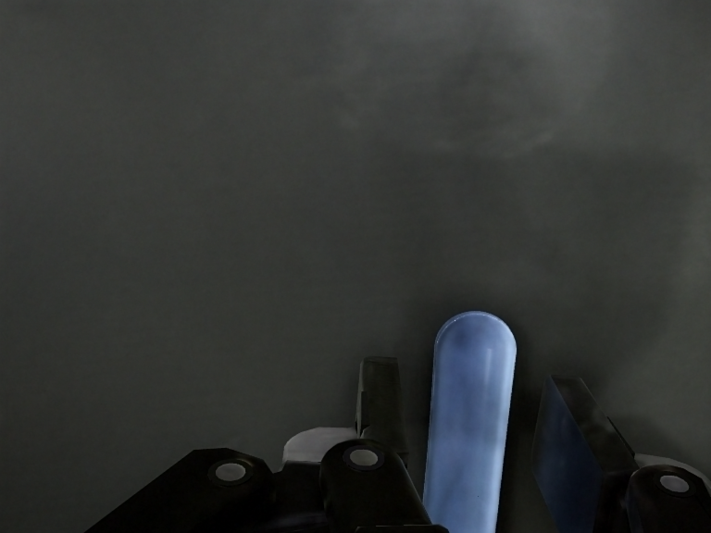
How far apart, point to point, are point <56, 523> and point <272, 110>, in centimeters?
10.3cm
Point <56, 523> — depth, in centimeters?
18.6cm
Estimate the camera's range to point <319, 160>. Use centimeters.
16.5cm
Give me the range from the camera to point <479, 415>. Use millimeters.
176mm
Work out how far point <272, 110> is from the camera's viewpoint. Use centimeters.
16.2cm
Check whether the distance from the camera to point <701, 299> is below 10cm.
no
